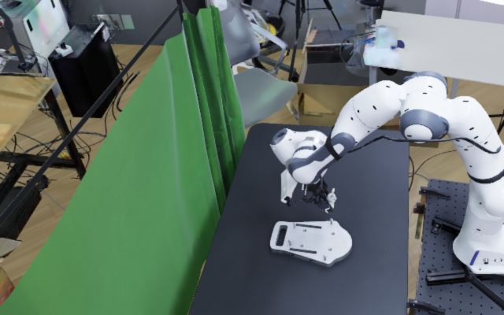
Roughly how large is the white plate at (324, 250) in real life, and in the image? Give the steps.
Real span ≈ 28.6 cm
Edge pixels: (274, 227), (351, 249)
Span in pixels = √((351 − 274)² + (249 − 227)²) = 80 px
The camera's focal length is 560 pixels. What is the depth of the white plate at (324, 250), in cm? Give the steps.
Distance = focal length × real span ÷ span in pixels = 560 × 28.6 ÷ 80 = 200.2 cm
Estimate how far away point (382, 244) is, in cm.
192.9
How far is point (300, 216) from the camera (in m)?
2.061
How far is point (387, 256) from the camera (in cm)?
189.0
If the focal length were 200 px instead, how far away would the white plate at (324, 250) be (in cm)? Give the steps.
Distance = focal length × real span ÷ span in pixels = 200 × 28.6 ÷ 80 = 71.5 cm
